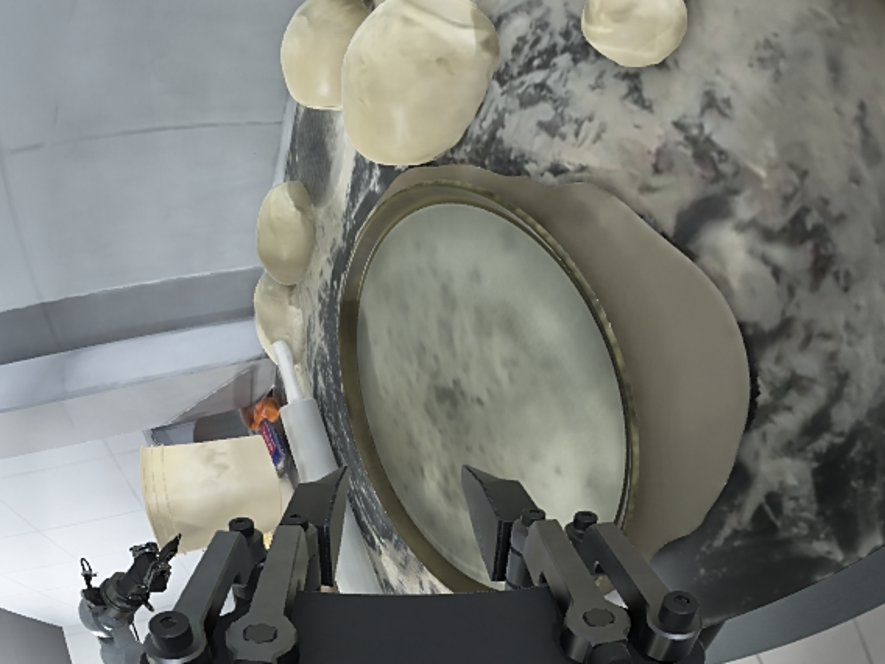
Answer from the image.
How big is the sideways gap from the hand to pixel <482, 3>, and which way?
(A) left: 6.7 centimeters (B) right: 6.7 centimeters
Answer:
B
which direction should the robot hand go, and how much, to face pixel <731, 427> straight on
(A) right: 17.4 centimeters and up: 0.4 centimeters (B) left: 17.4 centimeters and up: 0.4 centimeters
Answer:
A
How far should I advance the hand so its fingertips are level with pixel <581, 106>?
(A) 8.2 centimeters (B) 5.5 centimeters
Answer:
A
Give me the in-plane correction for aiming the gripper at pixel <581, 106>.
(A) right: 11.4 centimeters and down: 18.9 centimeters (B) right: 11.4 centimeters and up: 18.9 centimeters (C) left: 11.4 centimeters and down: 18.9 centimeters (D) left: 11.4 centimeters and up: 18.9 centimeters
Answer:
B
if the hand moves 30 centimeters straight ahead, does it still fall short of pixel <482, 3>
(A) Yes (B) No
Answer:
B
